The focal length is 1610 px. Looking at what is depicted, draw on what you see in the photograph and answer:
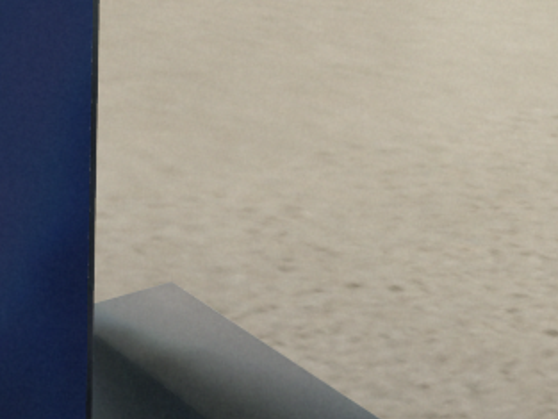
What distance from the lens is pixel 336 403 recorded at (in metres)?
0.193

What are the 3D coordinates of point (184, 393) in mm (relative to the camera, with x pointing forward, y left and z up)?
(194, 11, -22)

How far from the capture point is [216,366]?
0.658 feet

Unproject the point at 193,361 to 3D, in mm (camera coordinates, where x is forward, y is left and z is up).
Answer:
(202, 11, -19)

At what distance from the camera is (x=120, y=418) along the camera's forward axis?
0.206 metres

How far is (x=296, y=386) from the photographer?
19.7 cm

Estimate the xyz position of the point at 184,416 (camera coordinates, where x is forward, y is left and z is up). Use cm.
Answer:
(19.3, 1.1, -2.5)

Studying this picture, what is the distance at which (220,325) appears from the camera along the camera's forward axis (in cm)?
21.1

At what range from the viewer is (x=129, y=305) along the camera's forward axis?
215 millimetres

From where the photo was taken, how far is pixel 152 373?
0.652 ft

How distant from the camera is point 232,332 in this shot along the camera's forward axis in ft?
0.686

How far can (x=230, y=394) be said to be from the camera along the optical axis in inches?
7.65
